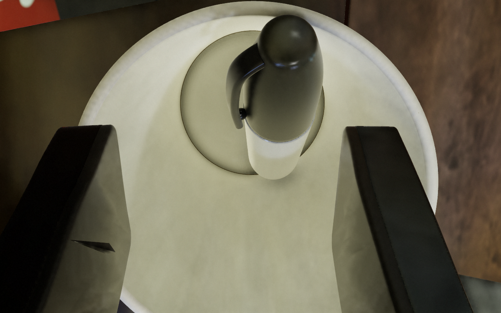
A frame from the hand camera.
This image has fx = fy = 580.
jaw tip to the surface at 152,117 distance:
11.9 centimetres
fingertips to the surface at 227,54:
15.8 centimetres
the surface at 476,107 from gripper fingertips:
20.3 centimetres
